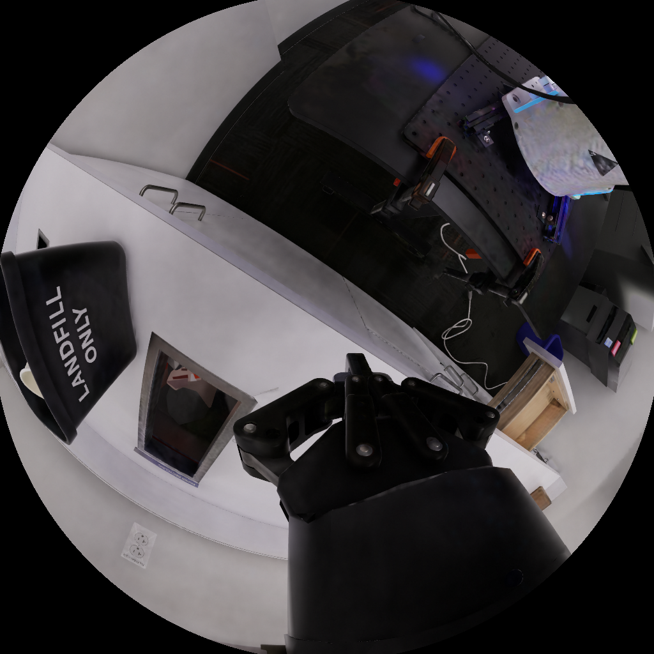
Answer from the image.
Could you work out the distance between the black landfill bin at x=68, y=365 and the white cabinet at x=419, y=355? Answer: approx. 69.6 cm
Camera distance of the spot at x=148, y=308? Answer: approx. 22.1 cm
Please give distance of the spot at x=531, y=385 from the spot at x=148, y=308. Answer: approx. 81.0 cm
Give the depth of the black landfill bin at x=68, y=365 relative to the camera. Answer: approx. 11.1 cm
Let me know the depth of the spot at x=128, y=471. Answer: approx. 33.9 cm
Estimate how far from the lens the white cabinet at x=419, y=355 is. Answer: approx. 60.1 cm
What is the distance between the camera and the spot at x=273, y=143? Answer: approx. 79.8 cm
